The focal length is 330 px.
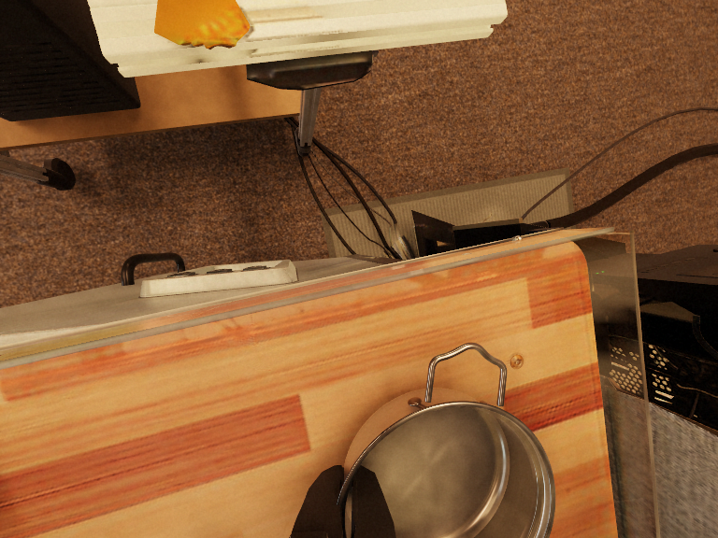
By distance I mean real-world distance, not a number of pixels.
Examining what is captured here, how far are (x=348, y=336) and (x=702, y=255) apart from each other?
493 millimetres

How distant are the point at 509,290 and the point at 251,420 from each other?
0.483 ft

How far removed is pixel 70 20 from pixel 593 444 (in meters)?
0.545

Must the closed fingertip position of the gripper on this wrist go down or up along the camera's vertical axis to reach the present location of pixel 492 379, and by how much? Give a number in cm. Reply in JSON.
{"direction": "up", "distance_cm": 4.0}

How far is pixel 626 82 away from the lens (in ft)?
2.619

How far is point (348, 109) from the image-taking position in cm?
67.0

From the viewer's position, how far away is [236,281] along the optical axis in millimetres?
246

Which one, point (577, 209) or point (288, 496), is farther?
point (577, 209)

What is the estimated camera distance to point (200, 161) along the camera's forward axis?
621 mm

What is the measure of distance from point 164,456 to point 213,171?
1.912ft

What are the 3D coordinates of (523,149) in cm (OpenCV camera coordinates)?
(37.9, -27.5, 75.5)

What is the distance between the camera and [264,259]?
65.6 centimetres

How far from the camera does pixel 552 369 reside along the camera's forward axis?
0.613 ft

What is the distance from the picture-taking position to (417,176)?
0.709 m

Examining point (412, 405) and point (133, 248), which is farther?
point (133, 248)

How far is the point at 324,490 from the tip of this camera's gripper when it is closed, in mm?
23

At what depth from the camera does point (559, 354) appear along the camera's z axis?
7.36 inches

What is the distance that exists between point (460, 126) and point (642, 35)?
540 mm

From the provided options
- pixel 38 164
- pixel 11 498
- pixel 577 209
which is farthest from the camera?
pixel 577 209

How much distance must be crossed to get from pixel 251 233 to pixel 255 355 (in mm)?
533

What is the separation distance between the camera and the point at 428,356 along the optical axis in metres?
0.171

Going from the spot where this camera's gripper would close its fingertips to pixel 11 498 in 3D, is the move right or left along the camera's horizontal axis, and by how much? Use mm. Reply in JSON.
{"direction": "left", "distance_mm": 140}

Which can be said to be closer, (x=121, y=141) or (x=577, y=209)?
(x=121, y=141)

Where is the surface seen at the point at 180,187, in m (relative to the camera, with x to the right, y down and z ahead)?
(-0.336, -0.154, 0.617)

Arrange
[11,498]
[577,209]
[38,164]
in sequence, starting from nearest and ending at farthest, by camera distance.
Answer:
[11,498]
[38,164]
[577,209]

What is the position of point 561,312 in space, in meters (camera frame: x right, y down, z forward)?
(0.115, 0.025, 0.185)

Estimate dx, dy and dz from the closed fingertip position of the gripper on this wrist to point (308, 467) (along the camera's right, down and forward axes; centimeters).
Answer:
(-2.0, -0.2, 1.2)
